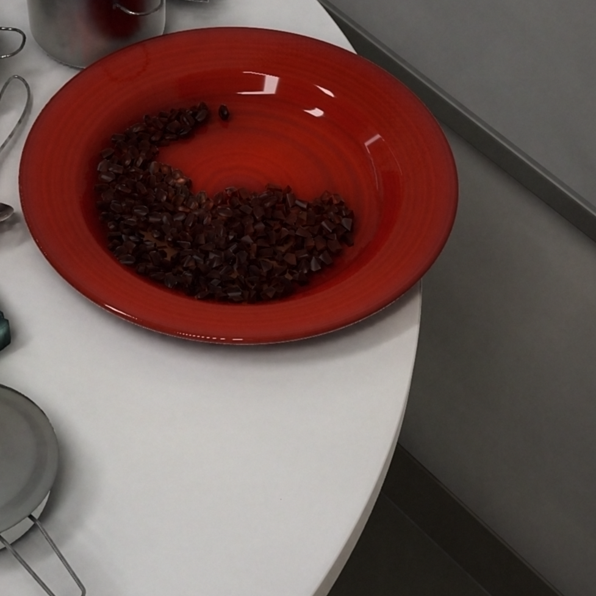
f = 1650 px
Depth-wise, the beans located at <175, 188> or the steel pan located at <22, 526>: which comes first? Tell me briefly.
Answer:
the steel pan
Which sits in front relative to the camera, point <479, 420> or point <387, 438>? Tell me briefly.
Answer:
Point <387, 438> is the nearer one.
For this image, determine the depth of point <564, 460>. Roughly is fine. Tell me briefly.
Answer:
It's roughly 5 feet from the lens.
